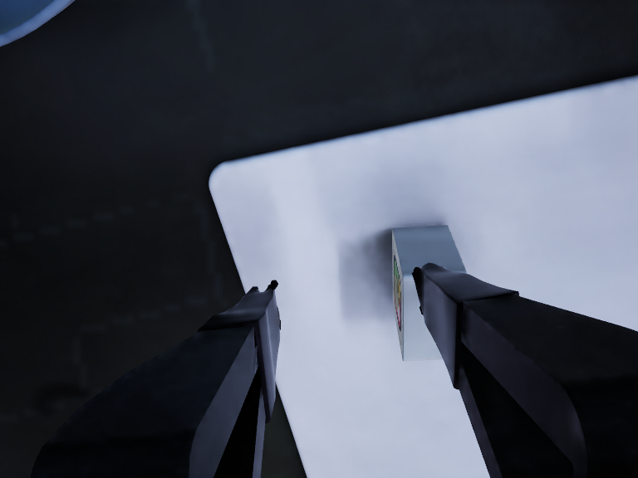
Input: If I'm looking through this camera, how far away is the spot at 582,380 in mm?
Output: 76 mm.
Input: How far does the camera sit from the spot at 143,186 in mm?
Output: 227 mm.
Input: Tell me the distance from the camera to the spot at 627,203. In mm, please.
Output: 228 mm.
Input: Along the viewing direction, how far away is the spot at 568,408 in mm?
Output: 74 mm.
Input: I'd like to know the distance between the spot at 31,202 and the spot at 582,380. In mm, please.
Output: 211 mm.
Input: How much further from the lens than the spot at 409,27 is the spot at 342,275 in mm?
Output: 39 mm.
